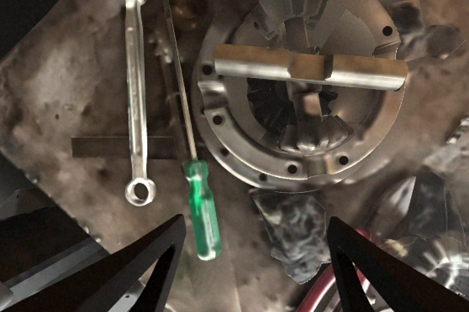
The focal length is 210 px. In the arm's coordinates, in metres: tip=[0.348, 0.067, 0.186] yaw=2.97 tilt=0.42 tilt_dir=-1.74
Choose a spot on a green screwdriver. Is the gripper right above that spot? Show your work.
Green screwdriver: at (205, 226)
Where the gripper would land: (258, 186)
Gap right in the image ≈ -0.054 m
Gap up in the image ≈ -0.043 m
Image right, in the arm's axes = (cos(yaw), sin(yaw)) = (cos(2.97), sin(2.97)) = (-0.985, 0.171)
Image up, in the arm's axes = (-sin(yaw), cos(yaw)) = (-0.171, -0.985)
Move = gap right × image right + gap up × image up = -0.054 × (-0.985, 0.171) + (-0.043) × (-0.171, -0.985) = (0.061, 0.033) m
New position = tip + move = (0.348, 0.067) + (0.061, 0.033) = (0.409, 0.100) m
Length of the move = √(0.061² + 0.033²) = 0.069 m
Lined up (within 0.02 m)? 0.069 ≥ 0.02, so no
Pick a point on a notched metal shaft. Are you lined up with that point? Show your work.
Notched metal shaft: at (382, 78)
Where the gripper would land: (258, 186)
Gap right in the image ≈ 0.080 m
Gap up in the image ≈ 0.091 m
Image right, in the arm's axes = (cos(yaw), sin(yaw)) = (cos(2.97), sin(2.97)) = (-0.985, 0.171)
Image up, in the arm's axes = (-sin(yaw), cos(yaw)) = (-0.171, -0.985)
Move = gap right × image right + gap up × image up = 0.080 × (-0.985, 0.171) + 0.091 × (-0.171, -0.985) = (-0.094, -0.076) m
New position = tip + move = (0.348, 0.067) + (-0.094, -0.076) = (0.254, -0.009) m
Length of the move = √((-0.094)² + (-0.076)²) = 0.121 m
Lined up (within 0.02 m)? 0.121 ≥ 0.02, so no
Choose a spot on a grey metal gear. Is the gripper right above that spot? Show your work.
Grey metal gear: at (277, 6)
Where the gripper would land: (258, 186)
Gap right in the image ≈ 0.009 m
Gap up in the image ≈ 0.145 m
Image right, in the arm's axes = (cos(yaw), sin(yaw)) = (cos(2.97), sin(2.97)) = (-0.985, 0.171)
Image up, in the arm's axes = (-sin(yaw), cos(yaw)) = (-0.171, -0.985)
Move = gap right × image right + gap up × image up = 0.009 × (-0.985, 0.171) + 0.145 × (-0.171, -0.985) = (-0.034, -0.141) m
New position = tip + move = (0.348, 0.067) + (-0.034, -0.141) = (0.314, -0.074) m
Length of the move = √((-0.034)² + (-0.141)²) = 0.145 m
Lined up (within 0.02 m)? 0.145 ≥ 0.02, so no
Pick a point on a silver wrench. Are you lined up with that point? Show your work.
Silver wrench: at (138, 142)
Where the gripper would land: (258, 186)
Gap right in the image ≈ -0.135 m
Gap up in the image ≈ 0.043 m
Image right, in the arm's axes = (cos(yaw), sin(yaw)) = (cos(2.97), sin(2.97)) = (-0.985, 0.171)
Image up, in the arm's axes = (-sin(yaw), cos(yaw)) = (-0.171, -0.985)
Move = gap right × image right + gap up × image up = -0.135 × (-0.985, 0.171) + 0.043 × (-0.171, -0.985) = (0.126, -0.065) m
New position = tip + move = (0.348, 0.067) + (0.126, -0.065) = (0.474, 0.002) m
Length of the move = √(0.126² + (-0.065)²) = 0.142 m
Lined up (within 0.02 m)? 0.142 ≥ 0.02, so no
